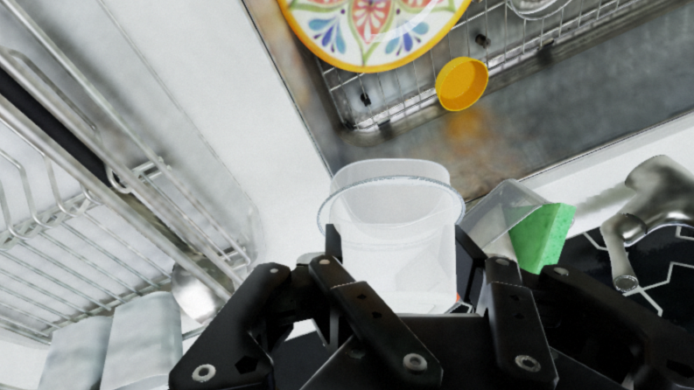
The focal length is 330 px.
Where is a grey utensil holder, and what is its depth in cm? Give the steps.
Location: (90, 374)
Edges: (39, 383), (181, 333)
Size in pixels = √((181 - 39)² + (383 - 333)²) = 151 px
True size ≈ 15.1 cm
Distance = focal length · true size / size in pixels = 330 · 15.1 / 151 = 33.0 cm
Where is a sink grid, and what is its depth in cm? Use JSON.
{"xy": [486, 44], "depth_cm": 48.4}
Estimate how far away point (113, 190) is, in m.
0.260
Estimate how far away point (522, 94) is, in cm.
50.0
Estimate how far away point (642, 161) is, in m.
0.403
